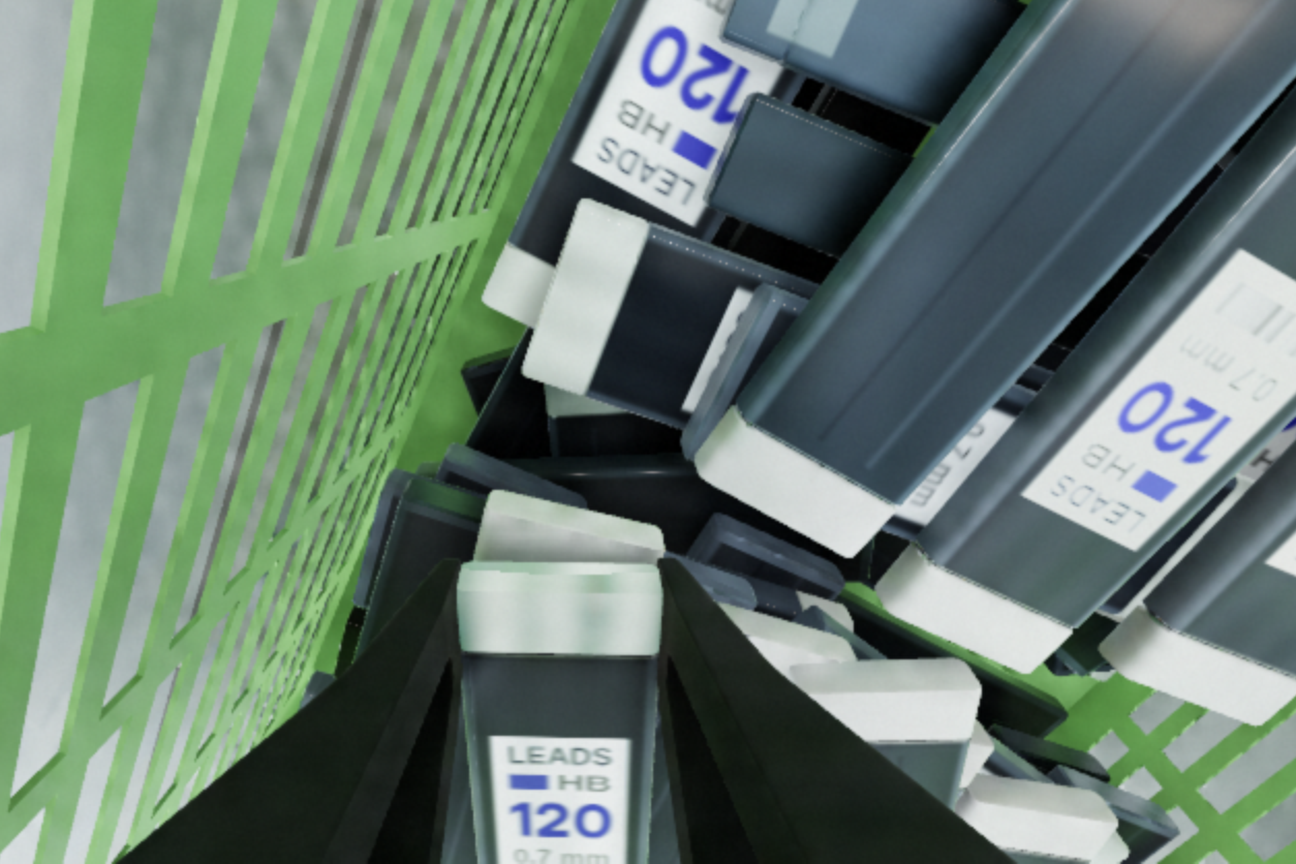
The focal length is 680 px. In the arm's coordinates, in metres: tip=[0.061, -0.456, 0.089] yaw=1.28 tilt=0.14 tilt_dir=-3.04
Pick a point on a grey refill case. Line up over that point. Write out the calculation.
Grey refill case: at (778, 304)
Spot straight below the gripper: (561, 559)
Error right in the picture: about 0.033 m
Error up in the picture: about 0.043 m
Picture right, in the arm's axes = (cos(yaw), sin(yaw)) = (cos(1.28), sin(1.28)) = (0.287, 0.958)
Picture up, in the arm's axes = (-sin(yaw), cos(yaw)) = (-0.958, 0.287)
Move = error right * picture right + error up * picture up = 0.033 * (0.287, 0.958) + 0.043 * (-0.958, 0.287) = (-0.032, 0.044) m
Goal = tip + move = (0.061, -0.456) + (-0.032, 0.044) = (0.029, -0.412) m
Length of the move = sqrt((-0.032)^2 + 0.044^2) = 0.054 m
Lined up before moving (within 0.02 m)? 0.054 >= 0.02, so no
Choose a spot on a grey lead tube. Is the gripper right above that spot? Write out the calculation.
Grey lead tube: at (1108, 100)
Spot straight below the gripper: (561, 559)
Error right in the picture: about 0.069 m
Error up in the picture: about 0.073 m
Picture right, in the arm's axes = (cos(yaw), sin(yaw)) = (cos(1.28), sin(1.28)) = (0.287, 0.958)
Picture up, in the arm's axes = (-sin(yaw), cos(yaw)) = (-0.958, 0.287)
Move = error right * picture right + error up * picture up = 0.069 * (0.287, 0.958) + 0.073 * (-0.958, 0.287) = (-0.050, 0.087) m
Goal = tip + move = (0.061, -0.456) + (-0.050, 0.087) = (0.011, -0.369) m
Length of the move = sqrt((-0.050)^2 + 0.087^2) = 0.100 m
Lined up (within 0.02 m)? 0.100 >= 0.02, so no
